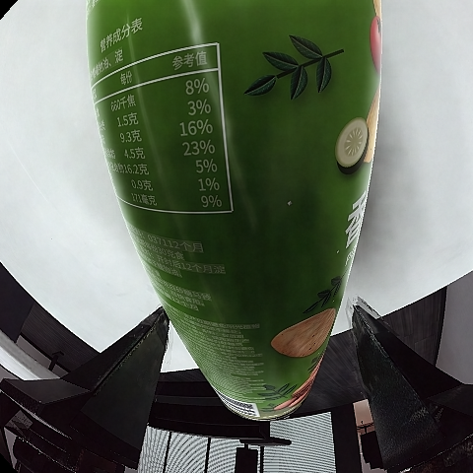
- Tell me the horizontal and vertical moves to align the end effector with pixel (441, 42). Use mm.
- 80 mm right; 131 mm up
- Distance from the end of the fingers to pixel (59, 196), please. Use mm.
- around 139 mm
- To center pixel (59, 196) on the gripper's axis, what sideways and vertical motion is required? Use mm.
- 124 mm left; 56 mm up
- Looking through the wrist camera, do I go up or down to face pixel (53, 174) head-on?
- up
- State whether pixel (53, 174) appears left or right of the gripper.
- left
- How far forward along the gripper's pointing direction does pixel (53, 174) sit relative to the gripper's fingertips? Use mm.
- around 26 mm
